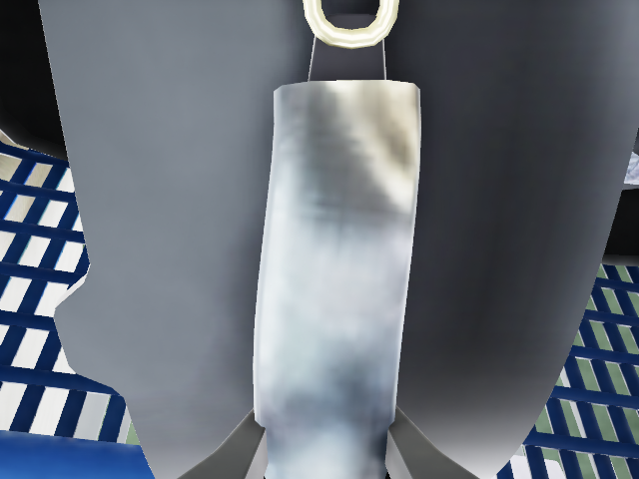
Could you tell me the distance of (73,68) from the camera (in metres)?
0.131

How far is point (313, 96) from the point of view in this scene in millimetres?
121

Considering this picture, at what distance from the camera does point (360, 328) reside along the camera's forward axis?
0.395 ft

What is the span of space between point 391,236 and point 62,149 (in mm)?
350

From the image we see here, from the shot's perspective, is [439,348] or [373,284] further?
[439,348]

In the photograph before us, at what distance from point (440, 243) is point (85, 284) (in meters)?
0.085

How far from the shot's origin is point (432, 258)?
0.525 ft

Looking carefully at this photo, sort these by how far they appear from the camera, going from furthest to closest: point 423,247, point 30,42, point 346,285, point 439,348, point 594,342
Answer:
point 594,342 > point 30,42 > point 439,348 > point 423,247 > point 346,285

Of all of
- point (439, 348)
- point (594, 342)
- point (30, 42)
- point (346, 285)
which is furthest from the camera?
point (594, 342)

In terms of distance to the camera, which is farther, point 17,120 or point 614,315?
point 614,315

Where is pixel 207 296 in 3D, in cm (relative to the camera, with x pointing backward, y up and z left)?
(-16.3, -1.4, 2.8)

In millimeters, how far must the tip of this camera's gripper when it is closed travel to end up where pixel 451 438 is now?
76

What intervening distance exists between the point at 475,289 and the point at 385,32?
7.2 centimetres

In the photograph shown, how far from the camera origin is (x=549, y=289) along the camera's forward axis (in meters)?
0.165

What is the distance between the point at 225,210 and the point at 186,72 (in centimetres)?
3.2

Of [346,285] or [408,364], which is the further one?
[408,364]

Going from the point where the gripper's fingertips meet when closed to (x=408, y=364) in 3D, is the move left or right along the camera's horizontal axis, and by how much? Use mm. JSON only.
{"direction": "right", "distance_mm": 23}

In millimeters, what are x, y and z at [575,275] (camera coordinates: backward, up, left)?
(-162, -9, -63)

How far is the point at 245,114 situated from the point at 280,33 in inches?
0.72

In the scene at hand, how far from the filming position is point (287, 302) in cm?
12.0

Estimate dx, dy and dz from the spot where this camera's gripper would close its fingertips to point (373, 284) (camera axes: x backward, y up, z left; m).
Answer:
(0.034, 0.034, -0.008)

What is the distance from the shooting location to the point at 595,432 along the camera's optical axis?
0.405 m

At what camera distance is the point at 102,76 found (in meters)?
0.132

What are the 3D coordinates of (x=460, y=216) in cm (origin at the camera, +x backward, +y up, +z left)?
(-15.4, 0.5, -3.3)

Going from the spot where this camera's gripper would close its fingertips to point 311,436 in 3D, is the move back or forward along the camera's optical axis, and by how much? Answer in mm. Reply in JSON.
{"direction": "back", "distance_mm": 25}

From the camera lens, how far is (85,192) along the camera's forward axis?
0.473 ft
